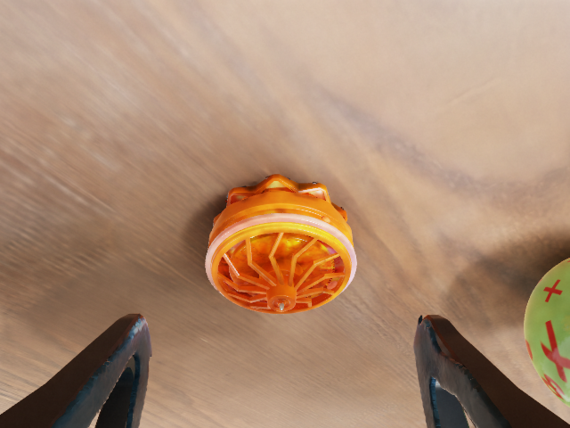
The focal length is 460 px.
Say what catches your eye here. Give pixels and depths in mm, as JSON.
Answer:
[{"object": "round orange toy", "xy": [310, 238], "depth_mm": 149}]

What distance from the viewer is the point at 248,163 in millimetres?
154

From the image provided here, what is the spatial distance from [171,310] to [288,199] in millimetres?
99

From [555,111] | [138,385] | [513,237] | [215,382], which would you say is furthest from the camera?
[215,382]

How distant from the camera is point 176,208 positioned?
168mm

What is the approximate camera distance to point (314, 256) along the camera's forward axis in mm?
153

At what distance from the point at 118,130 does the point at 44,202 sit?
0.046 m

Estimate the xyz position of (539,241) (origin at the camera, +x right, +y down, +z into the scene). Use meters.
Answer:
(0.101, 0.011, 0.184)

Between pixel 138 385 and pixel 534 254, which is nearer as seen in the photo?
pixel 138 385

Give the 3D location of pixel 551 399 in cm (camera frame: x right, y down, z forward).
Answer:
(16.6, 11.6, 28.9)

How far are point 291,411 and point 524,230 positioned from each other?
19.0 centimetres

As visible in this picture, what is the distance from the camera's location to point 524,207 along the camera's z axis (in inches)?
6.71

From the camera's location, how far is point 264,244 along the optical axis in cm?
14.8

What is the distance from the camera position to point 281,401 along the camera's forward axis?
0.940 ft

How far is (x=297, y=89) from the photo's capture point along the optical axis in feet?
0.444

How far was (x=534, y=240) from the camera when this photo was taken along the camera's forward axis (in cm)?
18.3

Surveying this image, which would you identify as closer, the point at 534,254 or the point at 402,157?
the point at 402,157

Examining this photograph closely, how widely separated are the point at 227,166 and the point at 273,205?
0.022m
